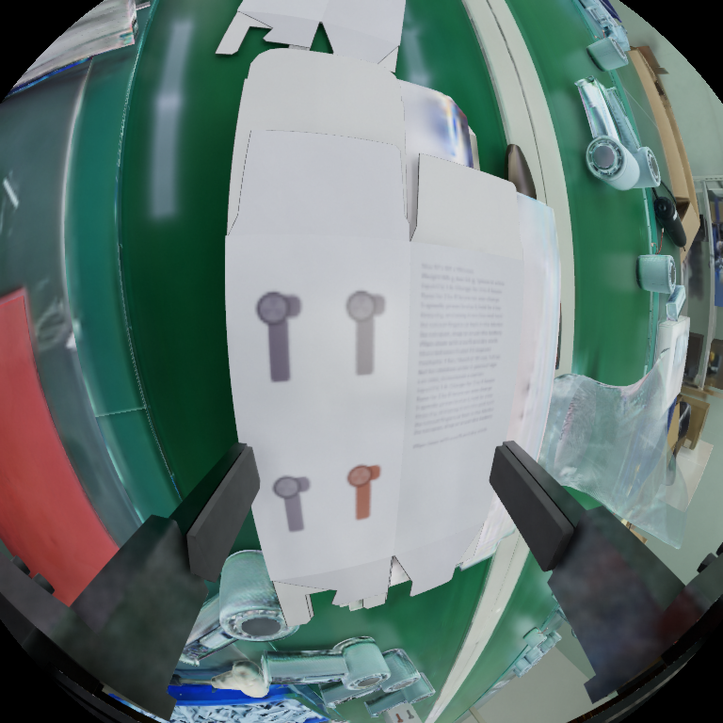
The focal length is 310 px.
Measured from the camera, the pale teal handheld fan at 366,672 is 0.22 m away.
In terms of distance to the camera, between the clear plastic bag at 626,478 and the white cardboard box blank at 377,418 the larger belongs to the clear plastic bag.
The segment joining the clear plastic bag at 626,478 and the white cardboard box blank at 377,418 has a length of 0.23 m.
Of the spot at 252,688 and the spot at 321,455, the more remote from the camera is the spot at 252,688.
